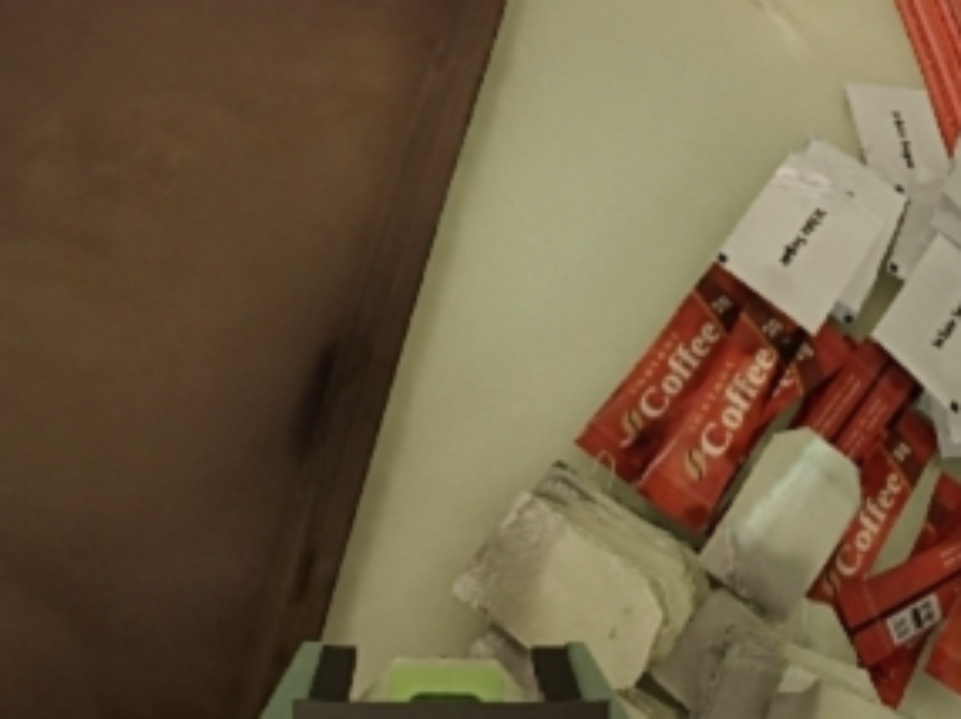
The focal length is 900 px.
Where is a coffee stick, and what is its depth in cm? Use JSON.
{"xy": [898, 603], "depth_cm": 27.8}
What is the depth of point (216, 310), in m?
0.316
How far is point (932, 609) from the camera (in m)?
0.277
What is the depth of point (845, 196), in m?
0.293
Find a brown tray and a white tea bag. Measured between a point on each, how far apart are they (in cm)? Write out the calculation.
Brown tray: pixel (25, 367), depth: about 31.2 cm
White tea bag: pixel (566, 572), depth: about 26.2 cm
Gap across the image: about 20.5 cm
Depth gap = 31.2 - 26.2 = 5.0 cm
Straight-line distance = sqrt(gap across the image^2 + depth gap^2) = sqrt(20.5^2 + 5.0^2) = 21.1 cm
